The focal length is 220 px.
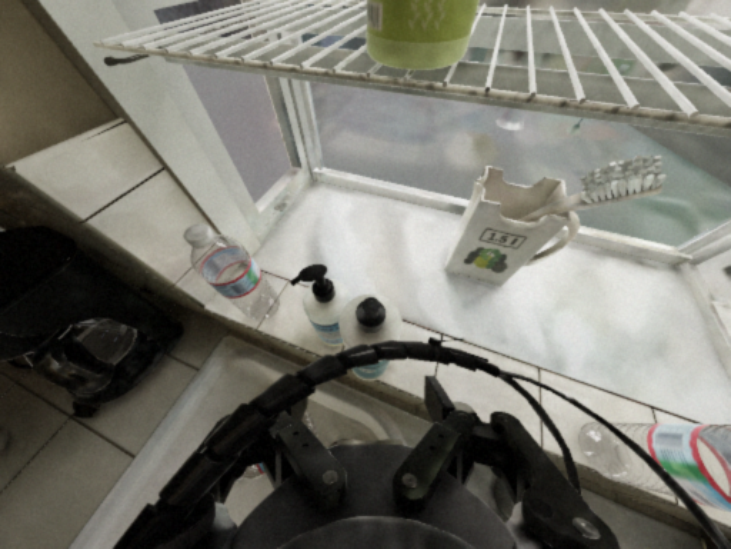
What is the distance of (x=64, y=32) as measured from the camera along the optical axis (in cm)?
18.8

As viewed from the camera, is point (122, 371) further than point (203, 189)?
Yes

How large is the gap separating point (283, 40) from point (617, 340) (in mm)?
619

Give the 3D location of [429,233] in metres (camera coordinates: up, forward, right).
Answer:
(0.094, 0.511, 0.146)

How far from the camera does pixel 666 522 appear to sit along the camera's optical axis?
324mm

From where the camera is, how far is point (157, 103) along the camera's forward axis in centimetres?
25.9

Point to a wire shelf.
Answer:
[596,99]

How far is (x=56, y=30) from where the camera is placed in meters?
0.189

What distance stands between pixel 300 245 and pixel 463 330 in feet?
1.221

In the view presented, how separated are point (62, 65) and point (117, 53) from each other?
0.045m

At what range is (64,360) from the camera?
31.1cm

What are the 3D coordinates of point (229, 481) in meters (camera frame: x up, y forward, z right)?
(-0.094, 0.102, -0.062)

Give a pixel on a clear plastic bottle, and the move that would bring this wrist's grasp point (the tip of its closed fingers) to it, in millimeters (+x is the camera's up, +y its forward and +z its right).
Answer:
(213,262), offset (98, 89, -183)

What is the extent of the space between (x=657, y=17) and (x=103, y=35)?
55.4 centimetres

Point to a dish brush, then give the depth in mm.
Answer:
[607,192], 242 mm

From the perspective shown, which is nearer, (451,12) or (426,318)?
(451,12)

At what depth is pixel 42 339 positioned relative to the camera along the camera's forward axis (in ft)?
0.985

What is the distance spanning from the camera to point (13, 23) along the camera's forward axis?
17.6 centimetres

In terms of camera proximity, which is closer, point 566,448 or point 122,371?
point 566,448

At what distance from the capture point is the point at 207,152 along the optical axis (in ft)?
1.102

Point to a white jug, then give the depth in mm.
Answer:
[494, 259], 381 mm

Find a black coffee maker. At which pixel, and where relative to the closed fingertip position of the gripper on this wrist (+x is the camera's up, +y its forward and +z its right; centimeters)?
(64, 293), offset (5.8, 11.8, -40.0)
